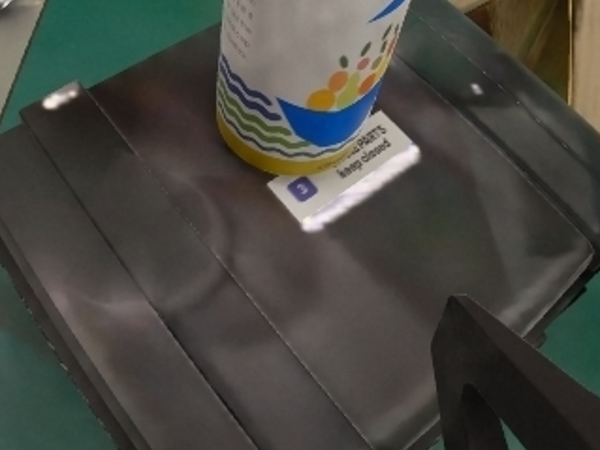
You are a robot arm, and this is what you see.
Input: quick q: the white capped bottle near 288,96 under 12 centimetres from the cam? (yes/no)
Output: no
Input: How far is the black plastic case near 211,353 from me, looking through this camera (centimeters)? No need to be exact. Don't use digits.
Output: twenty-four centimetres
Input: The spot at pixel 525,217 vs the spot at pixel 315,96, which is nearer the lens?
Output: the spot at pixel 315,96
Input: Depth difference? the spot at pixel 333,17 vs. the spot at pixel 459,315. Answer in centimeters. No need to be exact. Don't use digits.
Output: nine centimetres
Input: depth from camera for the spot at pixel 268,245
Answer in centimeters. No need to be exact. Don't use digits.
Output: twenty-seven centimetres
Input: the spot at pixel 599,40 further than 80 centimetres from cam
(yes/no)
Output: no
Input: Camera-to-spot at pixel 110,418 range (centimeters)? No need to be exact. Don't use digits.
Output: twenty-four centimetres
